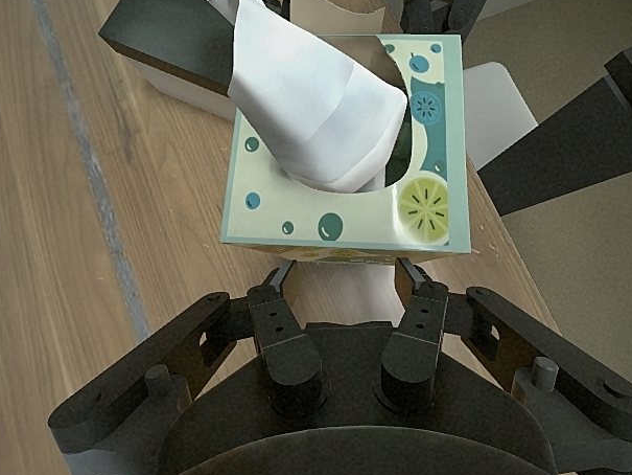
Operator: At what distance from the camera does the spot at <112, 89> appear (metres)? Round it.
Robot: I'd estimate 0.37 m.
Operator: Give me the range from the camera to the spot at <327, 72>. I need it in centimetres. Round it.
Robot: 7 cm or so.
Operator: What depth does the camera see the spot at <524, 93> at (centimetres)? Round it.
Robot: Its depth is about 116 cm.
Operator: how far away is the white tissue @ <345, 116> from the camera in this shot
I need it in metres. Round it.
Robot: Estimated at 0.08 m.
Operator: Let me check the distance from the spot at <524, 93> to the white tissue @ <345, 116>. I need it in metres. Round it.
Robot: Just about 1.75 m.
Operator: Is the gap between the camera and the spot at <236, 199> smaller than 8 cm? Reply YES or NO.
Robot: NO.
